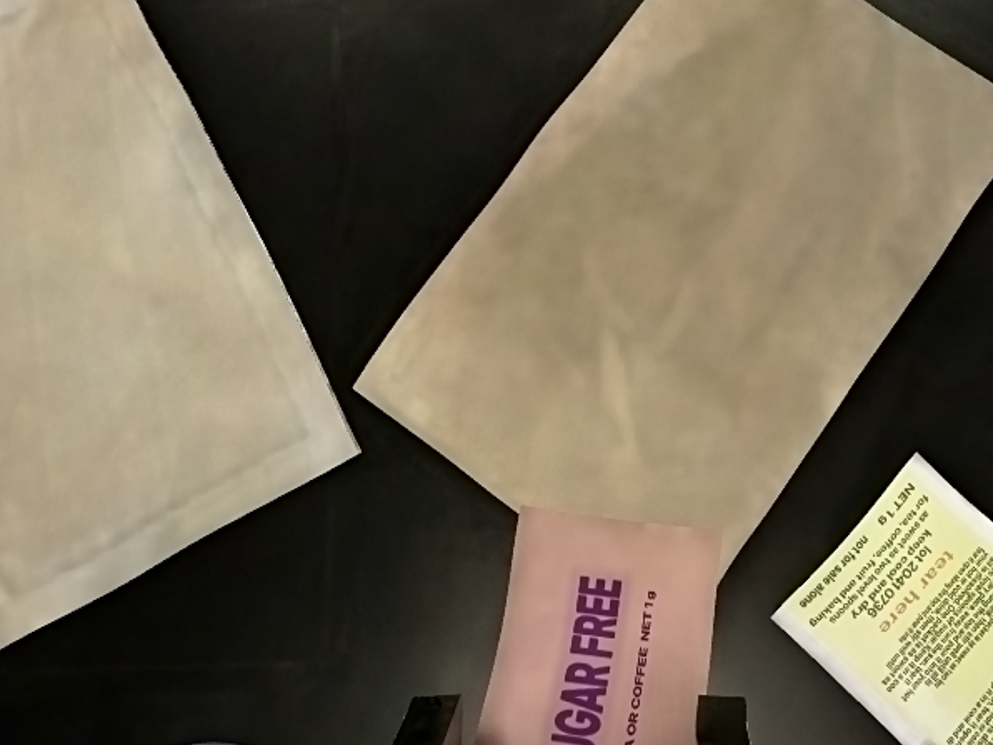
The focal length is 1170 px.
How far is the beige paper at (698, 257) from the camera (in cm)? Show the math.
Physical size ≈ 10.5 cm
Edges: (531, 144), (862, 369)
Apparent size = √((862 − 531)² + (369 − 144)²) = 400 px
Depth = focal length × physical size ÷ apparent size = 1170 × 10.5 ÷ 400 = 30.7 cm
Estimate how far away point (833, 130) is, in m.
0.315
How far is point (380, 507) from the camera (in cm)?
30.7
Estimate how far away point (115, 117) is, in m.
0.323
